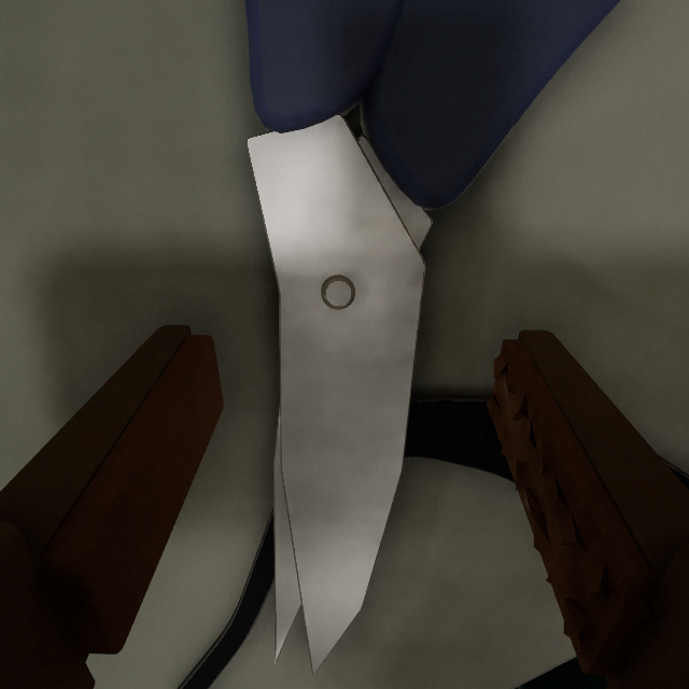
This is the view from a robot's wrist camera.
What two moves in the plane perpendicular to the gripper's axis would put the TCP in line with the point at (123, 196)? 0.043 meters left; 0.016 meters up
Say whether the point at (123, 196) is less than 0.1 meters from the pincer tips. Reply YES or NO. YES
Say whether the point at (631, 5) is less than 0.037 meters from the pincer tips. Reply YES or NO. NO
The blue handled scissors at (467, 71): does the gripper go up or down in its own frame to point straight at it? up
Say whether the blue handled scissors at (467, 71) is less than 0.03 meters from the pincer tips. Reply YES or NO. NO
